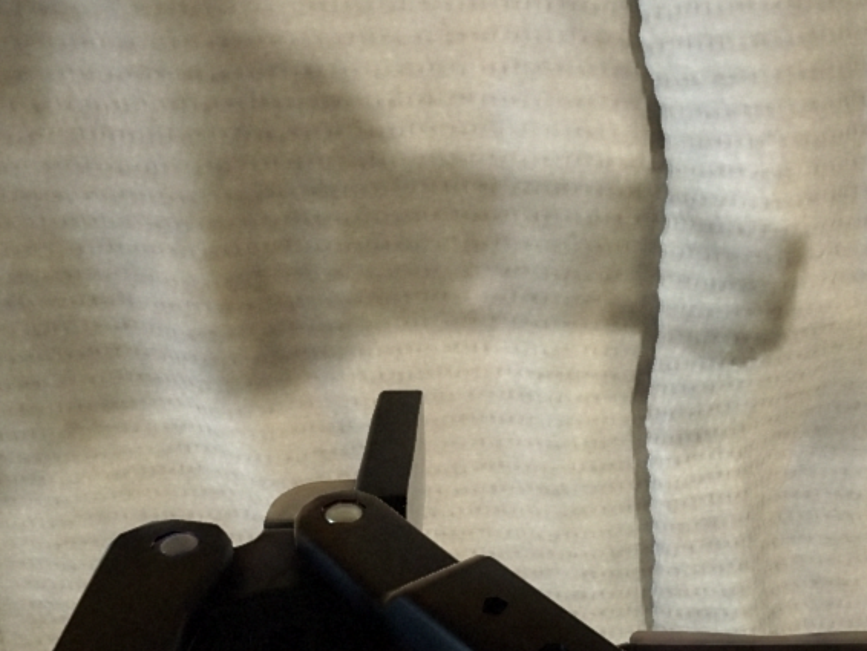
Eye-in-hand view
horizontal and vertical fingertip correction for the point at (300, 264) (inches; use signs: + is right and down) = -2.8, -0.6
end effector advance needed to reach the point at (300, 264) (inches) = 1.8
the point at (149, 386) depth (from camera) (inches) = 8.7
the point at (149, 386) horizontal offset from tool tip (inches; positive means right) = -4.3
